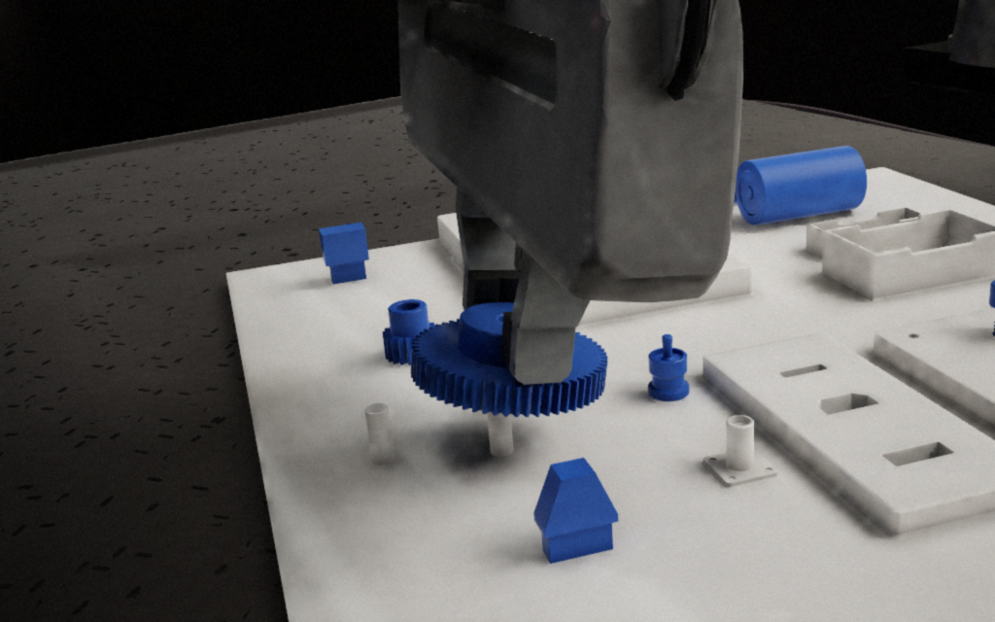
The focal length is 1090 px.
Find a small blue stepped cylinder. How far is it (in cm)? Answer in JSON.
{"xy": [667, 377], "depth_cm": 38.0}
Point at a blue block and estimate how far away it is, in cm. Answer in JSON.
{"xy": [580, 516], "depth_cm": 29.3}
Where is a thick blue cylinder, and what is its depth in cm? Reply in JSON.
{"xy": [778, 178], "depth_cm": 54.6}
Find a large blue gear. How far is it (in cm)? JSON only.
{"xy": [441, 370], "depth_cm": 32.7}
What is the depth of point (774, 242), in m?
0.535
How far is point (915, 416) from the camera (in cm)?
34.2
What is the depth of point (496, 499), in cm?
33.2
